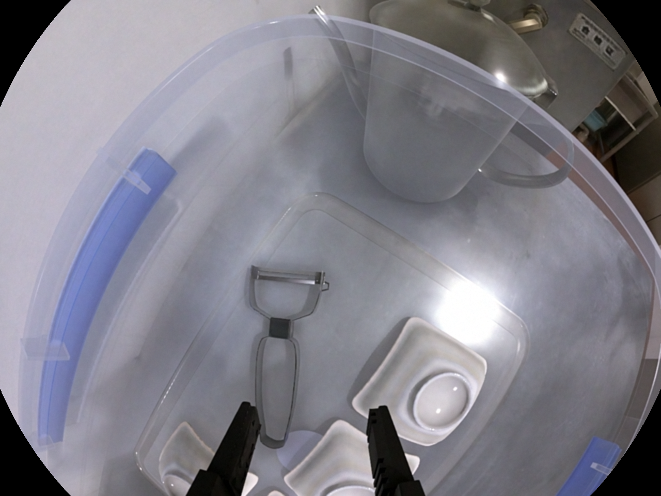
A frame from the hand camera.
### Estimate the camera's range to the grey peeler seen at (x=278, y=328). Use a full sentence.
Measured from the camera, the grey peeler seen at (x=278, y=328) is 15.9 cm away.

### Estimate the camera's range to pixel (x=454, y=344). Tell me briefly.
The range from the camera to pixel (x=454, y=344) is 14.6 cm.

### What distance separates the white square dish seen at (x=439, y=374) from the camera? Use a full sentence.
The camera's distance to the white square dish seen at (x=439, y=374) comes out to 12.1 cm.

